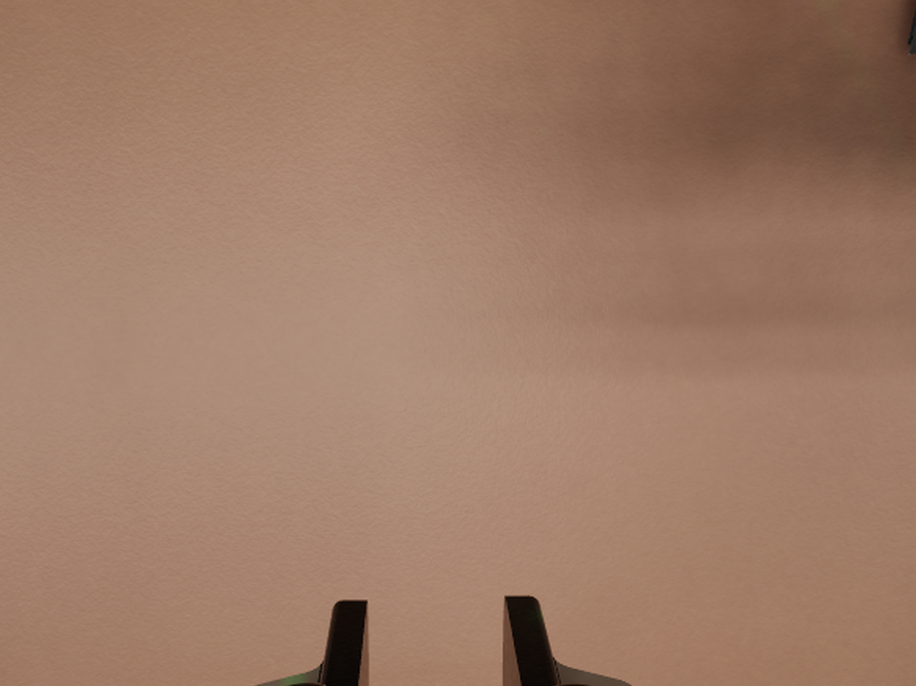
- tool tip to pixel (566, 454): 323 mm
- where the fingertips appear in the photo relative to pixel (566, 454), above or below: below
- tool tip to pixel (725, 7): 364 mm
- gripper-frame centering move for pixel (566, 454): right 65 mm; down 59 mm
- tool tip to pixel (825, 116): 367 mm
